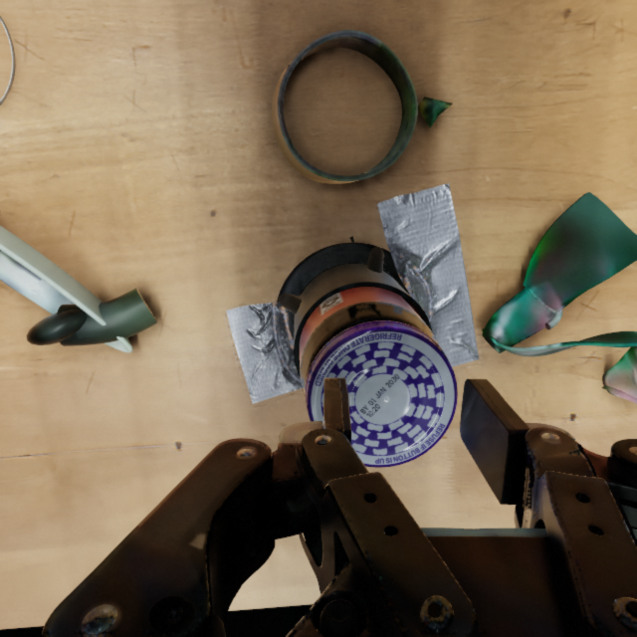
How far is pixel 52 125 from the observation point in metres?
0.310

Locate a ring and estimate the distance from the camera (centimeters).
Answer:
(360, 44), 29.2 centimeters

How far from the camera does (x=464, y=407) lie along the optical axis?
0.165 meters

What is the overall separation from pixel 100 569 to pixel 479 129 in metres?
0.319

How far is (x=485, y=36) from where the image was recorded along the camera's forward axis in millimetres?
307

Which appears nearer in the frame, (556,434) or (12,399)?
(556,434)

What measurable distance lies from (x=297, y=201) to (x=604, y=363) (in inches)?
9.82

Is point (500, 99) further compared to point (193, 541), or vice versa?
point (500, 99)

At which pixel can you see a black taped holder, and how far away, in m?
(432,293), 0.344 m

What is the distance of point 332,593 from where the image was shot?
81mm

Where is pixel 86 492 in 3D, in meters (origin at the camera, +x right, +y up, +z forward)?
(-0.173, -0.129, 0.373)

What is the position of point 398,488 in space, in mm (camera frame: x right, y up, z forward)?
(61, -129, 382)

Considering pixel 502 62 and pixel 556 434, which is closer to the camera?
pixel 556 434

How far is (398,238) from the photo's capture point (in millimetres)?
335

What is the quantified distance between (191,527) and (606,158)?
348mm

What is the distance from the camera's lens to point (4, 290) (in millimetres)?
334

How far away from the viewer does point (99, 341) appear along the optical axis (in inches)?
12.39

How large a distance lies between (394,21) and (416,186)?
98mm

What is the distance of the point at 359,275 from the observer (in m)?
0.292
